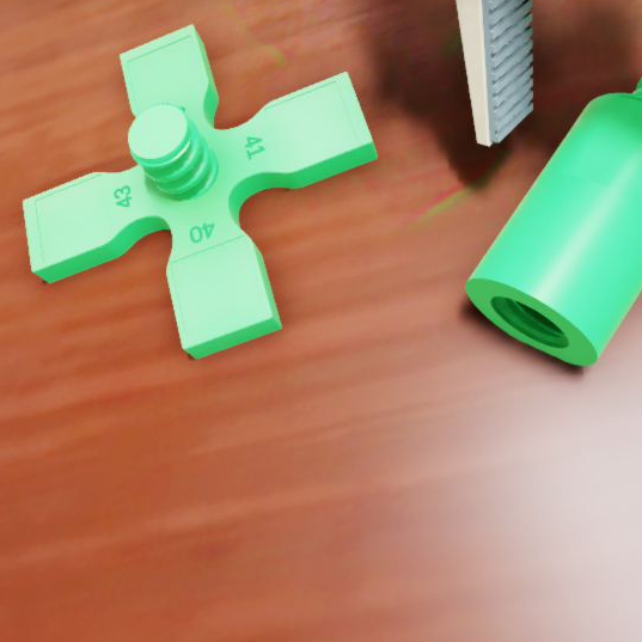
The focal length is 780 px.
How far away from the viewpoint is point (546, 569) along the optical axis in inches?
8.71

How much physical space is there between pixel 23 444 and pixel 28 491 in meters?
0.017

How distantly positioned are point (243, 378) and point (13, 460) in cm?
8.7

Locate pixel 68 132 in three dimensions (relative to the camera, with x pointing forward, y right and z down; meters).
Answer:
(0.319, -0.103, -0.077)

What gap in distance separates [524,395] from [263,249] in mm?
102

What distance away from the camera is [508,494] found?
230 millimetres

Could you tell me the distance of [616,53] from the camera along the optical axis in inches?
10.70

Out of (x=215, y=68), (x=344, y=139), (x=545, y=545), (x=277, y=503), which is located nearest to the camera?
(x=545, y=545)

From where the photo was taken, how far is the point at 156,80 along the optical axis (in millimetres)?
302

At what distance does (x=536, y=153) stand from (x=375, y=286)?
7.0 centimetres

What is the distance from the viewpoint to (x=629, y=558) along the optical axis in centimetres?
21.7

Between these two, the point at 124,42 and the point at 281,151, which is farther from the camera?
the point at 124,42

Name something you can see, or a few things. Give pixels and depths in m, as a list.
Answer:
- green column (530, 288): 0.207 m

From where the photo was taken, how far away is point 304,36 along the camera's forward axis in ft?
1.006

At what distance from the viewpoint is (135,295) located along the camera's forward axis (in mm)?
284

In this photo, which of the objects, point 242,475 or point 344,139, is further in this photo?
point 344,139

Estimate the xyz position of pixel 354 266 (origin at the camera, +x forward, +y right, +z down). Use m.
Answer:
(0.267, 0.011, -0.019)

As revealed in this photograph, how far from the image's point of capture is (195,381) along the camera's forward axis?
0.266 metres
